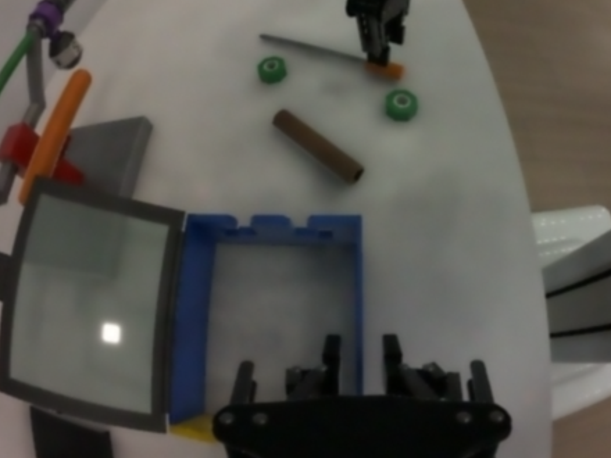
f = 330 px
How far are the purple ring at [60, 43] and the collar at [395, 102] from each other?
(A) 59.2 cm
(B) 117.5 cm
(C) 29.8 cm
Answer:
(C)
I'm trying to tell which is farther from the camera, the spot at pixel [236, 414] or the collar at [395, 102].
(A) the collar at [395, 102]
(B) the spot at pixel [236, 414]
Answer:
(A)
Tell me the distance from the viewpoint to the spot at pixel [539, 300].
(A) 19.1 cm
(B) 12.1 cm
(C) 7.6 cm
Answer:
(A)
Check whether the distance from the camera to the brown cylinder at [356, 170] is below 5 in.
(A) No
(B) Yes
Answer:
(A)
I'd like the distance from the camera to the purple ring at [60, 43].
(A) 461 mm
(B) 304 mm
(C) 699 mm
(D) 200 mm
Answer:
(D)
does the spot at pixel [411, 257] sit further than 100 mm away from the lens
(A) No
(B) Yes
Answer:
(B)
